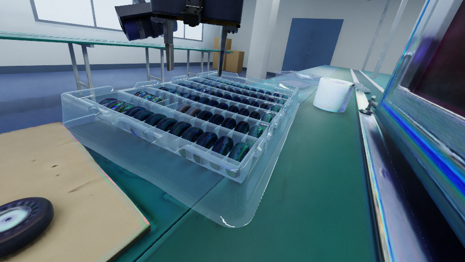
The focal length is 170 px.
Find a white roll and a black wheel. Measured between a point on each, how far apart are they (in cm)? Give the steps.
White roll: pixel (331, 93), depth ≈ 51.7 cm
Black wheel: pixel (6, 227), depth ≈ 12.0 cm
Difference across the image ≈ 47.8 cm
Depth difference = 51.7 - 12.0 = 39.7 cm
Straight-line distance = √(difference across the image² + depth difference²) = √(47.8² + 39.7²) = 62.1 cm
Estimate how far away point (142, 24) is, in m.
0.460
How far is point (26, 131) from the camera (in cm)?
24.7
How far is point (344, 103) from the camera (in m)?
0.523
